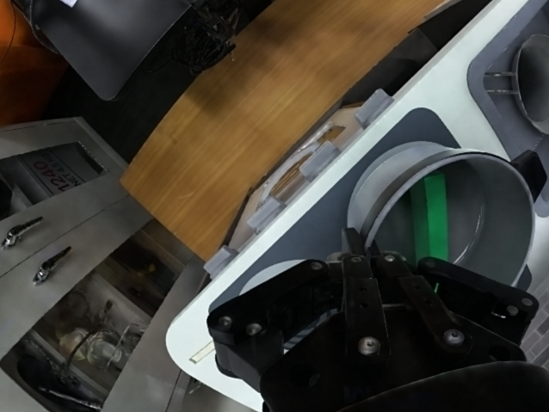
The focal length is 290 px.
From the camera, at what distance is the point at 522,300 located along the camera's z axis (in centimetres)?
7.7

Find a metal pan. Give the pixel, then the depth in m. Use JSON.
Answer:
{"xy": [543, 93], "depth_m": 0.227}

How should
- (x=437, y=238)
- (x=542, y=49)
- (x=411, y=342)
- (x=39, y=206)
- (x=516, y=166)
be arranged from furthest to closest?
(x=39, y=206)
(x=542, y=49)
(x=437, y=238)
(x=516, y=166)
(x=411, y=342)

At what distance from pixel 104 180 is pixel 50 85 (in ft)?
1.546

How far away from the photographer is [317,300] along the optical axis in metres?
0.117

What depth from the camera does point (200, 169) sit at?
0.747 m

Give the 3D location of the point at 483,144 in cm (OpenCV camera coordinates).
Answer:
(17.1, -5.1, 19.1)

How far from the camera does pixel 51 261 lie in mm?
483

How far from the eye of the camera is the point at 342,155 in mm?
202

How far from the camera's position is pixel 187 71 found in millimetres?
963

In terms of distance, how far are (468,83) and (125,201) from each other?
0.969 m

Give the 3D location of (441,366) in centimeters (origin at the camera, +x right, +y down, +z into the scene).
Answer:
(4.6, 4.6, 6.3)

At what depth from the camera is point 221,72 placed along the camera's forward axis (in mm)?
668

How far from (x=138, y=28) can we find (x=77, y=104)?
103.0 centimetres

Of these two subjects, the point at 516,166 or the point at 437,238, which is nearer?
the point at 516,166

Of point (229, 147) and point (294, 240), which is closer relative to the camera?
point (294, 240)

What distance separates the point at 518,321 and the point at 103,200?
0.967m

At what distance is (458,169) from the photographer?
0.590 ft
